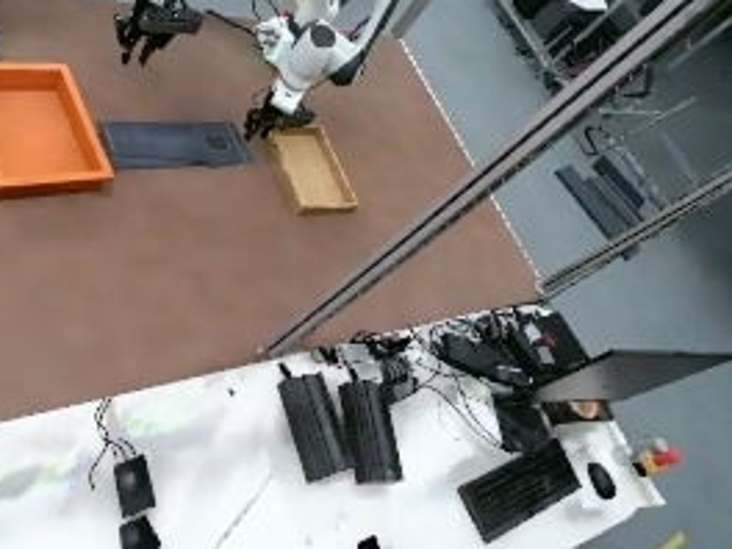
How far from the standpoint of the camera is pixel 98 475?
1079mm

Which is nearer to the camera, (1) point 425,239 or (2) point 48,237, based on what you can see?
(1) point 425,239

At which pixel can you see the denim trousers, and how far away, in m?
(217, 145), 1.747 m

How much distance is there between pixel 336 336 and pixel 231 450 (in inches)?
18.59

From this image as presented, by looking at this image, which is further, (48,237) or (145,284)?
(145,284)

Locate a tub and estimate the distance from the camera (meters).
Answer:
[54,145], 1.406 meters

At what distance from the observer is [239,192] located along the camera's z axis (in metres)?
1.717

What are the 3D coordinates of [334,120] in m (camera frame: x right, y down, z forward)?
(-0.130, -0.506, 2.151)

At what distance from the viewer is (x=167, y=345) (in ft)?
4.339

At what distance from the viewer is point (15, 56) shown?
4.851 ft

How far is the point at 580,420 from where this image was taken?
2.035 meters

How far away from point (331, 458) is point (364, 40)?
103.0 cm

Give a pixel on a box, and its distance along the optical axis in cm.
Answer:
[314,178], 193.1 cm

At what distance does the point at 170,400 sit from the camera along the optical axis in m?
1.264

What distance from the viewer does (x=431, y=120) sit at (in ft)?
8.201

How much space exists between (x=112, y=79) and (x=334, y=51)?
60.4 centimetres

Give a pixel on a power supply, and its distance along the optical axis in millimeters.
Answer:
(370, 431), 1507 millimeters

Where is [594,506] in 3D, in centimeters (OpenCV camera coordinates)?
(61.7, 66.8, 193.3)

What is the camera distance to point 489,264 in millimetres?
2236

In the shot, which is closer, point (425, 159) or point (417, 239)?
point (417, 239)

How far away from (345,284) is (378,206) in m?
0.789
